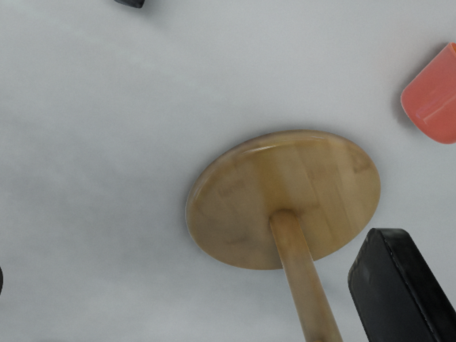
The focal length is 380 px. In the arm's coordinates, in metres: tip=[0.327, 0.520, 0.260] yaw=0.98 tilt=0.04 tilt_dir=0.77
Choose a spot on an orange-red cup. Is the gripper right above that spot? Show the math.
Orange-red cup: pixel (454, 90)
Where the gripper would land: (162, 4)
Error right in the picture ≈ 0.167 m
Error up in the picture ≈ -0.036 m
Picture right, in the arm's axes = (cos(yaw), sin(yaw)) = (cos(0.98), sin(0.98)) = (0.557, 0.830)
Picture up, in the arm's axes = (-sin(yaw), cos(yaw)) = (-0.830, 0.557)
Move = error right * picture right + error up * picture up = 0.167 * (0.557, 0.830) + (-0.036) * (-0.830, 0.557) = (0.123, 0.119) m
Goal = tip + move = (0.327, 0.520) + (0.123, 0.119) = (0.450, 0.639) m
Length of the move = sqrt(0.123^2 + 0.119^2) = 0.171 m
Lined up (within 0.02 m)? 0.171 >= 0.02, so no
